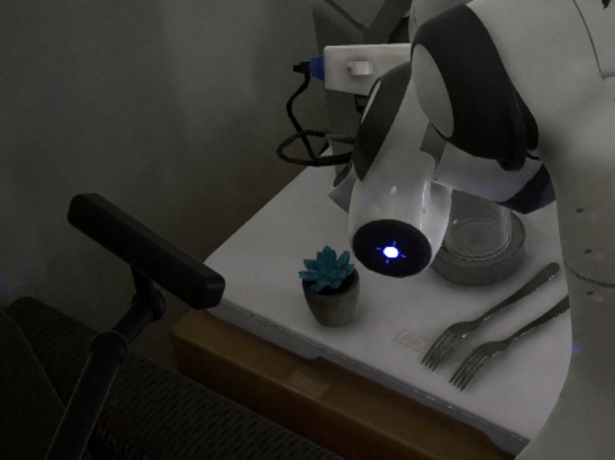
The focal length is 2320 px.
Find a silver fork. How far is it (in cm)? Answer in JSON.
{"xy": [559, 307], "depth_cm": 248.5}
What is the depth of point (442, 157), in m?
1.961
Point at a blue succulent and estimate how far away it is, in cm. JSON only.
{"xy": [336, 282], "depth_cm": 244.8}
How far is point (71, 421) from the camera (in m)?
1.862
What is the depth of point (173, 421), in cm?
248.3
